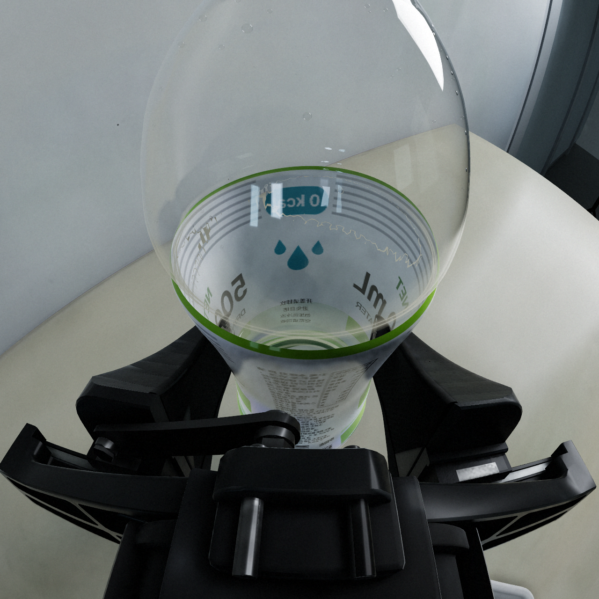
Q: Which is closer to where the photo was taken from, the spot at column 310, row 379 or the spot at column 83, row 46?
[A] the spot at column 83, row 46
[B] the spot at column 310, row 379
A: B
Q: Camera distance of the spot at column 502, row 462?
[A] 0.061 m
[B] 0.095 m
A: A
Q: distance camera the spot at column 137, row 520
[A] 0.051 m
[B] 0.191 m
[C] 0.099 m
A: A
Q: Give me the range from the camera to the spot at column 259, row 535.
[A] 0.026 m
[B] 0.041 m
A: A
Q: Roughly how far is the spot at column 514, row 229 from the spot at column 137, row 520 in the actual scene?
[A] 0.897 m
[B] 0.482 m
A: B
